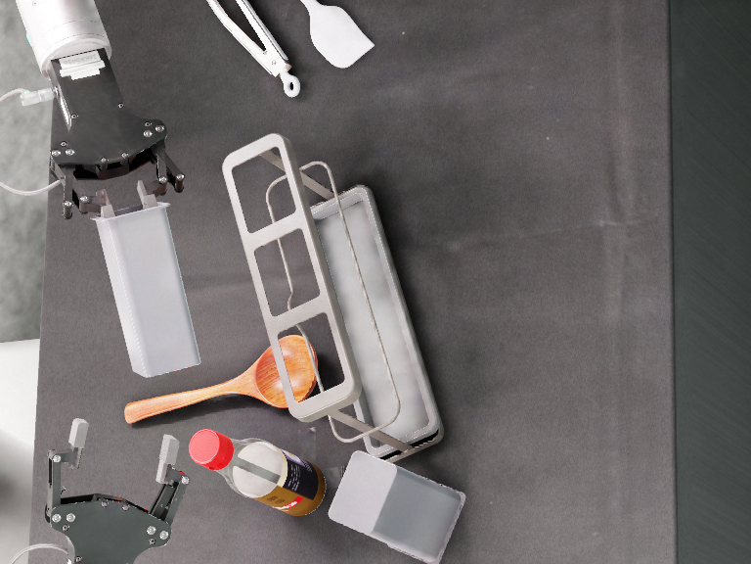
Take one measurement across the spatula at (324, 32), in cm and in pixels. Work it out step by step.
Physical size ~ 3.9 cm
Edge pixels: (313, 43), (347, 14)
Apparent size = sqrt((347 - 313)**2 + (43 - 14)**2) = 45 px
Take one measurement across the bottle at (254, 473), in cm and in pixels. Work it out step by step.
Physical size ~ 4.8 cm
Edge pixels: (244, 496), (269, 442)
Apparent size = sqrt((269 - 244)**2 + (496 - 442)**2) = 60 px
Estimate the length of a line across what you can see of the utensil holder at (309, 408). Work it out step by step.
Physical size ~ 25.2 cm
Edge pixels: (280, 134), (371, 436)
Apparent size = sqrt((371 - 280)**2 + (436 - 134)**2) = 315 px
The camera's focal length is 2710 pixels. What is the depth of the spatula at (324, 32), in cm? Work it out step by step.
Distance = focal length * physical size / apparent size = 2710 * 3.9 / 45 = 234.9 cm
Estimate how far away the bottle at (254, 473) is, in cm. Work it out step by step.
Distance = focal length * physical size / apparent size = 2710 * 4.8 / 60 = 216.8 cm
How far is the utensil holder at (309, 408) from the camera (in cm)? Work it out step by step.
Distance = focal length * physical size / apparent size = 2710 * 25.2 / 315 = 216.8 cm
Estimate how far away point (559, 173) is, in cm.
224.0
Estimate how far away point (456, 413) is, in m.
2.222
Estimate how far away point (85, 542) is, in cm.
193.7
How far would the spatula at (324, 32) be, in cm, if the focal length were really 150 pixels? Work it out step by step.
Distance = focal length * physical size / apparent size = 150 * 3.9 / 45 = 13.0 cm
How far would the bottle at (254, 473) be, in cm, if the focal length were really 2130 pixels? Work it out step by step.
Distance = focal length * physical size / apparent size = 2130 * 4.8 / 60 = 170.4 cm
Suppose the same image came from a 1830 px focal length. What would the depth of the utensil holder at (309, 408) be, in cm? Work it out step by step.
Distance = focal length * physical size / apparent size = 1830 * 25.2 / 315 = 146.4 cm
